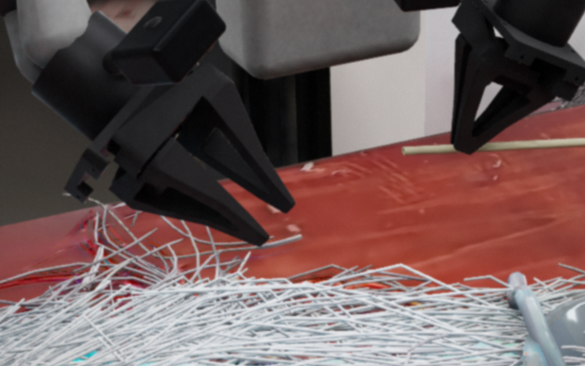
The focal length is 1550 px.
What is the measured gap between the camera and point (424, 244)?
1127 millimetres

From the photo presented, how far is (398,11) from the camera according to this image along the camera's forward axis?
4.410ft

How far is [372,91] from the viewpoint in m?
2.249

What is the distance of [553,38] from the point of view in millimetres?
1051

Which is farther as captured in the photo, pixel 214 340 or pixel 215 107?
pixel 214 340

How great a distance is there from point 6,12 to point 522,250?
443 millimetres

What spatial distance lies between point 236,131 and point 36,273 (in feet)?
1.120

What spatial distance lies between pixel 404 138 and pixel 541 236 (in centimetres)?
105.1

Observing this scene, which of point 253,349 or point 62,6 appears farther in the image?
point 253,349

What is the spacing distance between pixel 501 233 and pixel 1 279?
0.362 metres

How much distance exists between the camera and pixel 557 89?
41.31 inches

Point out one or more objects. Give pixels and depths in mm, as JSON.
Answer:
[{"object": "thin white string", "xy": [272, 243], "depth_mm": 1126}, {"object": "long thin cream rod", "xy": [510, 145], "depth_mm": 1115}]

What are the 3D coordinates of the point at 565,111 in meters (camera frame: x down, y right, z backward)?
(-0.061, 0.234, -1.334)

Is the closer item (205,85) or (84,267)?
(205,85)

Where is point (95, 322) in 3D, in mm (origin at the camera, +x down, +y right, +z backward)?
(87, -123, -967)

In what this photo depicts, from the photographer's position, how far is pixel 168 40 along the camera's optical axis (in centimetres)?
72.6

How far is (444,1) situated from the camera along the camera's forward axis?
1.026 meters

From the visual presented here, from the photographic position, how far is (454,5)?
1.029 m
